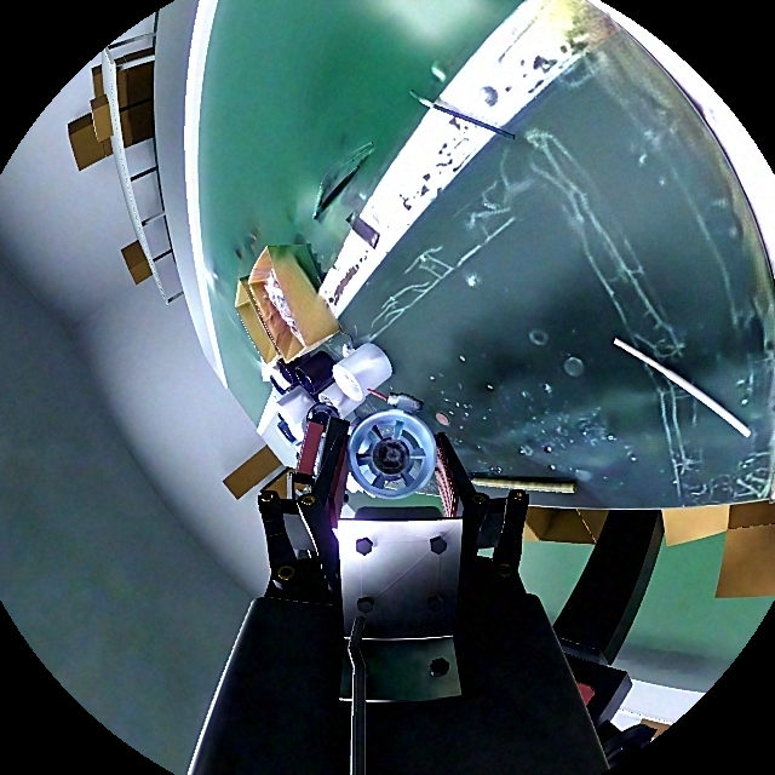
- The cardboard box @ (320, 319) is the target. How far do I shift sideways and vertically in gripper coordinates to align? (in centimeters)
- 9.6 cm to the left, then 6.8 cm up
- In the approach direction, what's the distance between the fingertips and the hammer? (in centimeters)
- 4.7 cm
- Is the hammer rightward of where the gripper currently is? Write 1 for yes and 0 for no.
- 1
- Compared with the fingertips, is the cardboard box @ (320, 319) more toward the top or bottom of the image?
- top
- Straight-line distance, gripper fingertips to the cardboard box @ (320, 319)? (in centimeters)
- 26.2 cm
